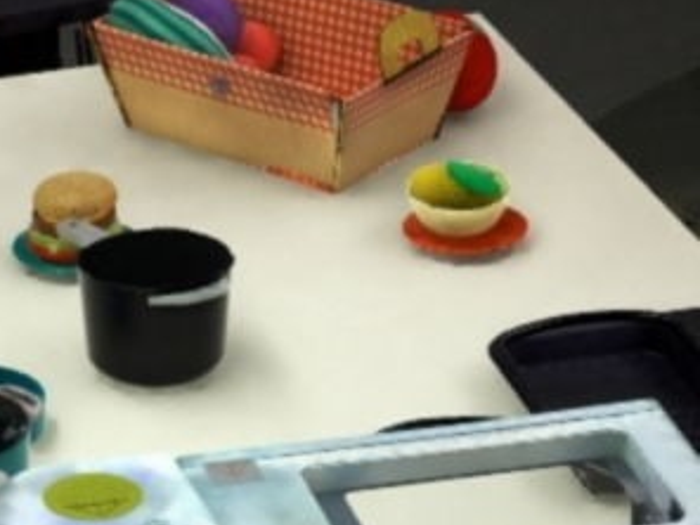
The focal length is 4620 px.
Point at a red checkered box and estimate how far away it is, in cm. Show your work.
Pixel: (374, 67)
Opposite edges: (87, 23), (443, 120)
Size in pixels = √((443 - 87)² + (120 - 23)²) = 369 px
Actual size ≈ 30.2 cm
Depth = focal length × actual size / size in pixels = 4620 × 30.2 / 369 = 378.1 cm
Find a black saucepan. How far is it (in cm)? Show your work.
Pixel: (147, 275)
Opposite edges: (80, 301), (229, 312)
Size in pixels = √((229 - 80)² + (312 - 301)²) = 149 px
Actual size ≈ 11.0 cm
Depth = focal length × actual size / size in pixels = 4620 × 11.0 / 149 = 341.1 cm
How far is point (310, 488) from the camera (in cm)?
287.6
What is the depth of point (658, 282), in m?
3.54
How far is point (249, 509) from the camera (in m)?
2.82
